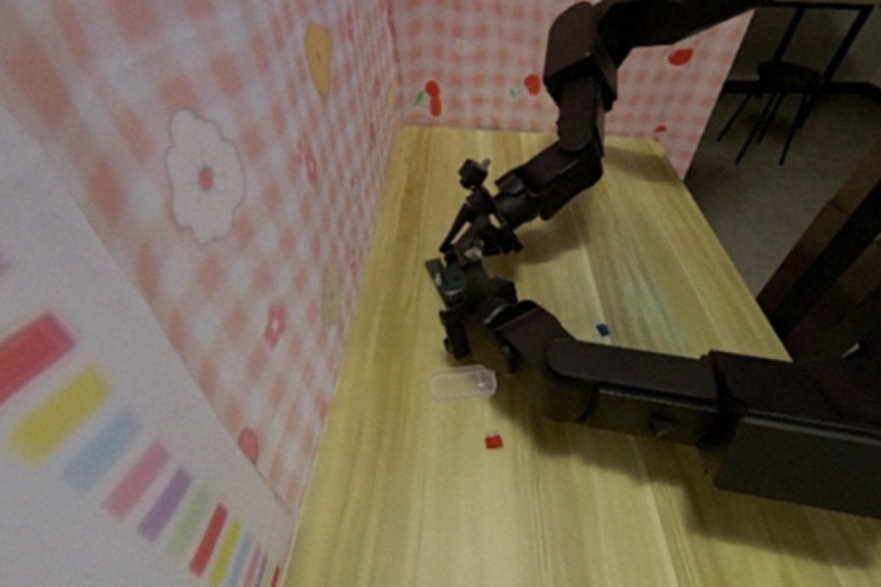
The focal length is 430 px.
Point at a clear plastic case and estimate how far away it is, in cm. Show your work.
Position in the image: (444, 391)
Endpoints: (431, 386), (496, 379)
Span in the image = √((496 − 431)² + (386 − 379)²) = 65 px
Physical span ≈ 7.9 cm
Distance = focal length × physical span ÷ span in the image = 430 × 7.9 ÷ 65 = 52.3 cm
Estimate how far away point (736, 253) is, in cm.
189.2
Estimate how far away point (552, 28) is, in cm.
71.4
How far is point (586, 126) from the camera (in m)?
0.580
